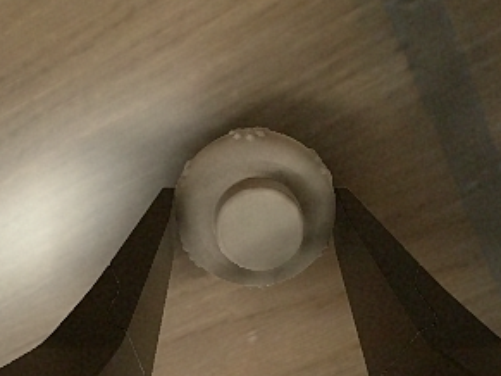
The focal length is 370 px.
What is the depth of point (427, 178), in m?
0.144
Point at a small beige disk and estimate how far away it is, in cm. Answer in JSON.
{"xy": [278, 194], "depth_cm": 10.3}
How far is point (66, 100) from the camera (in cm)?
13.7
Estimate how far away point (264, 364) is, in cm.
16.2
